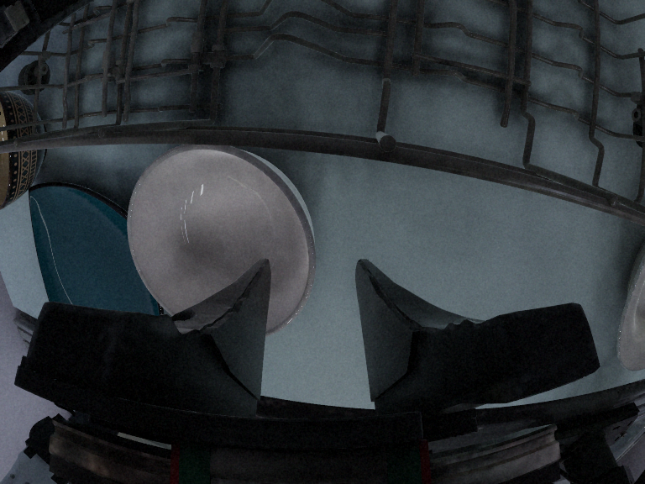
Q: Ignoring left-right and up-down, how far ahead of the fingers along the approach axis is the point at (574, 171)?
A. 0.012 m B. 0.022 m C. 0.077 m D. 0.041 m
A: D.
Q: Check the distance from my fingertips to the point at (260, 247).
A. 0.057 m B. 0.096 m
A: A.
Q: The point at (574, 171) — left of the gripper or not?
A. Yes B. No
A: B.
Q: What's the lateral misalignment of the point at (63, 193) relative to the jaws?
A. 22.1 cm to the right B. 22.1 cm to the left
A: B.
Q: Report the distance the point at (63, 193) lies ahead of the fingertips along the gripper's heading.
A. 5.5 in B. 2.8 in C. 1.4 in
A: B.
